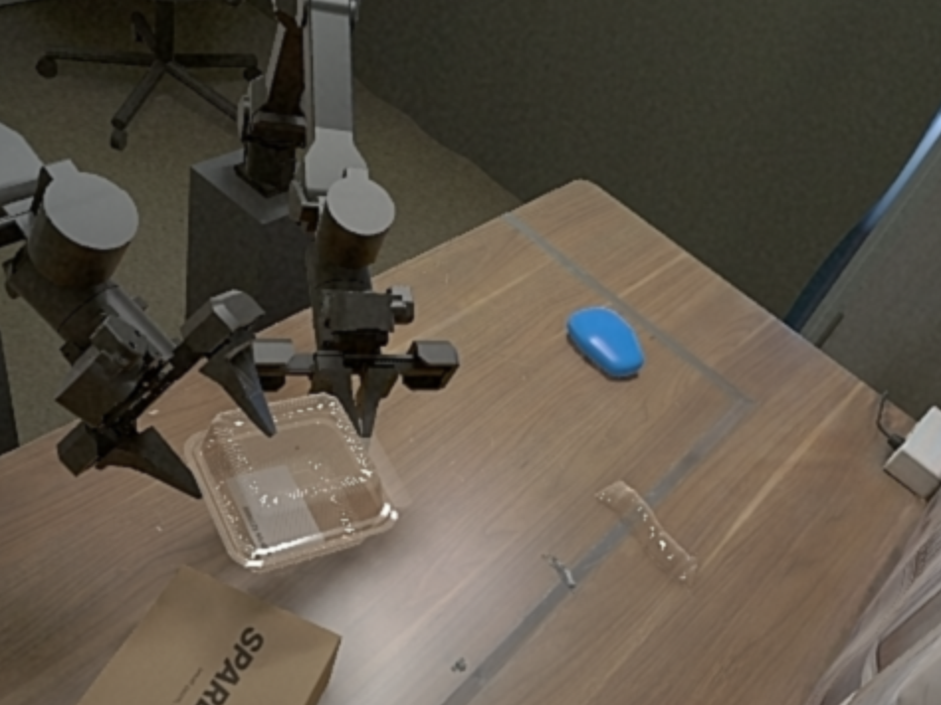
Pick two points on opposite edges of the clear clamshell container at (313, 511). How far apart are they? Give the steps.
Real span ≈ 15.7 cm
Edge pixels: (208, 508), (382, 446)
Span in pixels = √((382 − 208)² + (508 − 446)²) = 185 px
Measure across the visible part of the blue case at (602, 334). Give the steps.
Real span ≈ 11.6 cm
Edge pixels: (578, 310), (637, 370)
Span in pixels = √((637 − 578)² + (370 − 310)²) = 84 px
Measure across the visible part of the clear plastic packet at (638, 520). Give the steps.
Real span ≈ 14.7 cm
Edge pixels: (607, 487), (693, 577)
Span in pixels = √((693 − 607)² + (577 − 487)²) = 124 px
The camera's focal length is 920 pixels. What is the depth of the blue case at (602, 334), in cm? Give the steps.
Depth = focal length × real span ÷ span in pixels = 920 × 11.6 ÷ 84 = 127.0 cm
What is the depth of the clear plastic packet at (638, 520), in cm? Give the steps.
Depth = focal length × real span ÷ span in pixels = 920 × 14.7 ÷ 124 = 109.1 cm
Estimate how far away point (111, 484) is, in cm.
89.6
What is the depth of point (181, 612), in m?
0.744
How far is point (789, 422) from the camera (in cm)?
128.8
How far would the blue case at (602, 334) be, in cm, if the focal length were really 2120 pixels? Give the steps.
Depth = focal length × real span ÷ span in pixels = 2120 × 11.6 ÷ 84 = 292.8 cm
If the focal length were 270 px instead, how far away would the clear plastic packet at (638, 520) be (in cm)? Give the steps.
Depth = focal length × real span ÷ span in pixels = 270 × 14.7 ÷ 124 = 32.0 cm
